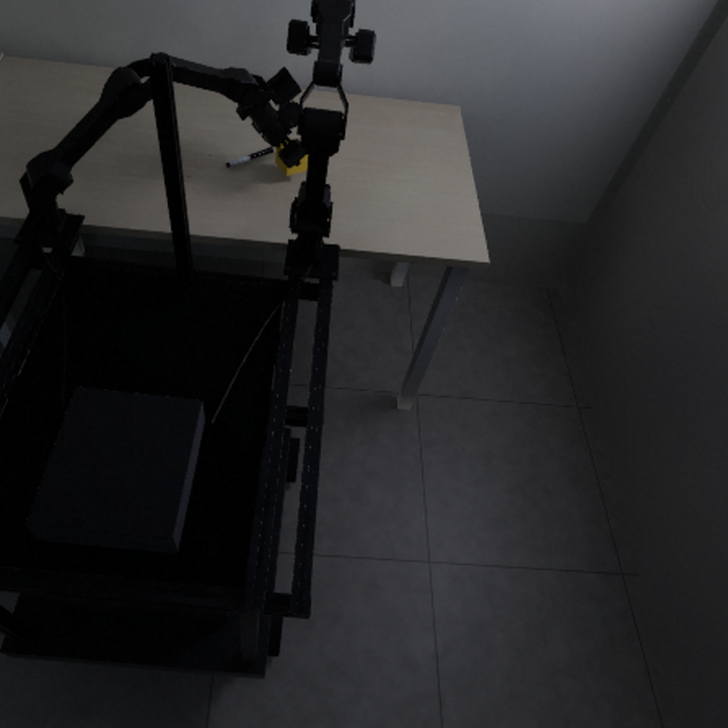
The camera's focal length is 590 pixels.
Camera-to-spot at (105, 328) range (m)? Leave out the unit.
1.19
Find how much deeper the spot at (666, 259) is than the spot at (723, 660) in this image. Use m. Leave out the unit.
0.36
i need the depth for the spot at (368, 699)
Use m. Leave out the unit.
1.53
What's the camera depth reading for the spot at (621, 106) (m)? Leave out the unit.
1.91
Can you tell how far the spot at (274, 80) is from the camera (m)? Leave out the unit.
1.31
how far the spot at (274, 80) from the spot at (108, 463)
Use m. Leave out the unit.
0.90
